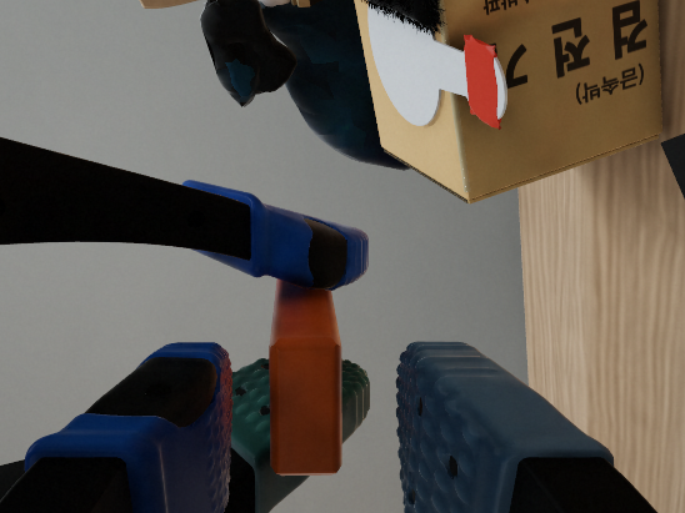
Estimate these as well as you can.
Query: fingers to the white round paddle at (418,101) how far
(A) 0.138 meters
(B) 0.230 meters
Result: (B) 0.230 meters
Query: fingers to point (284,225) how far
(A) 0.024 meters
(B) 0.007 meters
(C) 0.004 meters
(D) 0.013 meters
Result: (A) 0.024 meters
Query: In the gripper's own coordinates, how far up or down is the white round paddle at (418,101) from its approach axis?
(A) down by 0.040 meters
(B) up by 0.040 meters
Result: (A) down by 0.040 meters
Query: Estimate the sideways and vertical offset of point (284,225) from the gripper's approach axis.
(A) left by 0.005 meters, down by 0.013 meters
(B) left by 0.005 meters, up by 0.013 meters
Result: (B) left by 0.005 meters, up by 0.013 meters
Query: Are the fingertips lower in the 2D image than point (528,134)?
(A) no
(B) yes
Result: (B) yes
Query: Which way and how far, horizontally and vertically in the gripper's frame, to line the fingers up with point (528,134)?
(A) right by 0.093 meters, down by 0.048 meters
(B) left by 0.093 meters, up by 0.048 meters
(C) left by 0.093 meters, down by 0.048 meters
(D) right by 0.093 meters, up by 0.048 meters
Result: (A) right by 0.093 meters, down by 0.048 meters
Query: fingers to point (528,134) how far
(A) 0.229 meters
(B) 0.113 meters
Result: (A) 0.229 meters
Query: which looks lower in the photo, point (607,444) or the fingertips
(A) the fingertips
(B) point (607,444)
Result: (B) point (607,444)
